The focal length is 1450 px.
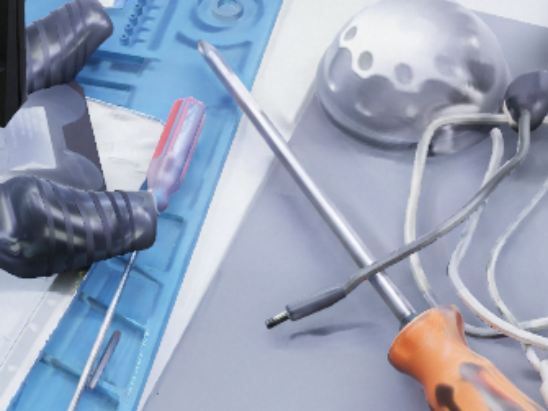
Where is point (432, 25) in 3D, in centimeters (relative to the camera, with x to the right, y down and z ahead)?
(6.8, -7.8, 64.0)

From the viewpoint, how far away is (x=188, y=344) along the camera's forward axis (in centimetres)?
58.0

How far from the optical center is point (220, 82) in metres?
0.67

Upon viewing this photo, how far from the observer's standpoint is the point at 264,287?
1.967ft

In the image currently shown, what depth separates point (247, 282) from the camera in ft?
1.97

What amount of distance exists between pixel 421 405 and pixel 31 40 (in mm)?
244

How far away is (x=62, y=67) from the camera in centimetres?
65.2

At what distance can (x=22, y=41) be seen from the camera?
0.41 m

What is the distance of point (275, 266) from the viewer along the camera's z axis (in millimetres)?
607

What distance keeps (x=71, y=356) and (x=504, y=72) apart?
0.764 feet

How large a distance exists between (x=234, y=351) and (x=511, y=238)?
0.424ft

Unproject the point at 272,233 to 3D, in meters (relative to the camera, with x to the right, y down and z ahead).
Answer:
(-0.001, 0.012, 0.619)

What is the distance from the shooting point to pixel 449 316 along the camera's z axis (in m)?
0.55

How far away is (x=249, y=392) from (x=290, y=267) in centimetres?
6.5

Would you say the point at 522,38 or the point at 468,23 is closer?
the point at 468,23

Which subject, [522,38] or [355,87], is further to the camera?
[522,38]
